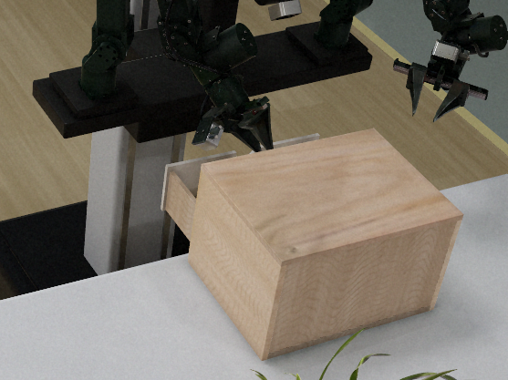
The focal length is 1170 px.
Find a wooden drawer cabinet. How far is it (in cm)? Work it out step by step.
Position in the image: (388, 251)
Edge pixels: (193, 269), (443, 194)
Size in the image = √((443 - 193)² + (269 - 194)²) = 261 px
Actual size ≈ 43.5 cm
Distance from the camera = focal length × actual size / size in the image = 1170 × 43.5 / 261 = 195.0 cm
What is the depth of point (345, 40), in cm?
227.0
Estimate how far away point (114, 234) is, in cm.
260.8
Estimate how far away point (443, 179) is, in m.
3.684
